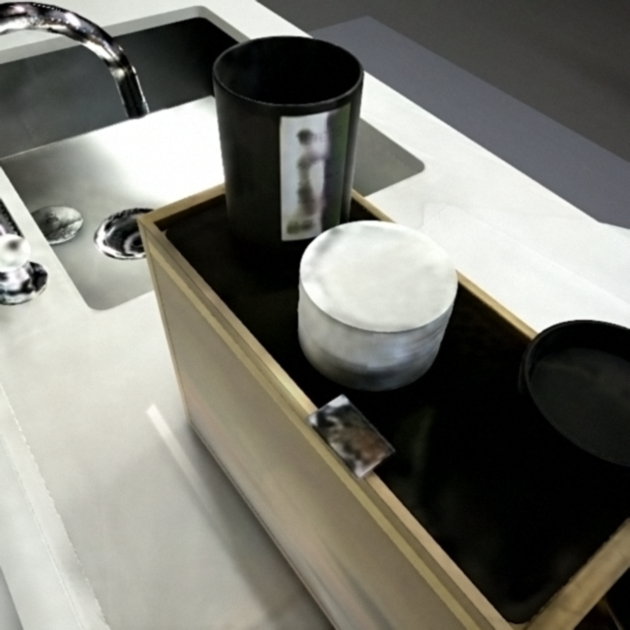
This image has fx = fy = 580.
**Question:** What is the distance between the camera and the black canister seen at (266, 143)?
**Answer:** 24.2 centimeters.

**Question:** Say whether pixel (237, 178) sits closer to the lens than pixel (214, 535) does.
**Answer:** Yes.

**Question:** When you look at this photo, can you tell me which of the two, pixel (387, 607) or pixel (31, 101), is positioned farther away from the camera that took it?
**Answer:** Pixel (31, 101).

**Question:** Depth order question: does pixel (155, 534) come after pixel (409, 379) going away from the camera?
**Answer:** Yes.

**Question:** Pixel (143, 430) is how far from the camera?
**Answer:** 44.4 centimeters.

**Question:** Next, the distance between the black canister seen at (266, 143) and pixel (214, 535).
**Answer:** 27.2 centimeters.

